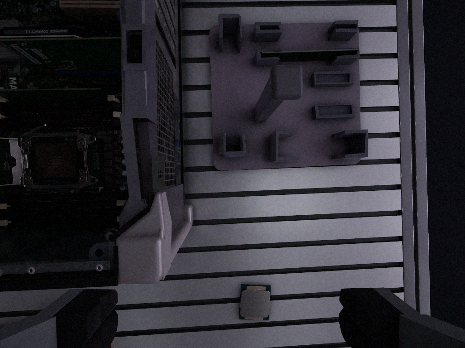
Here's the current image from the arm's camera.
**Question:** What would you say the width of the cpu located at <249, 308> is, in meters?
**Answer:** 0.045 m, roughly.

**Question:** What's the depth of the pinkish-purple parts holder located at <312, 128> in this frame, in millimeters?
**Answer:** It's 347 mm away.

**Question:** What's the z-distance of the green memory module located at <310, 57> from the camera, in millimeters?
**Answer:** Approximately 331 mm.

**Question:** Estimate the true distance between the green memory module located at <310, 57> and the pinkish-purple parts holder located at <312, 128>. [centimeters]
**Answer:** It comes to 9.9 cm.

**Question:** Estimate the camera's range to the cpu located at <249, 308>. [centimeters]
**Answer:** Maybe 34.7 cm.

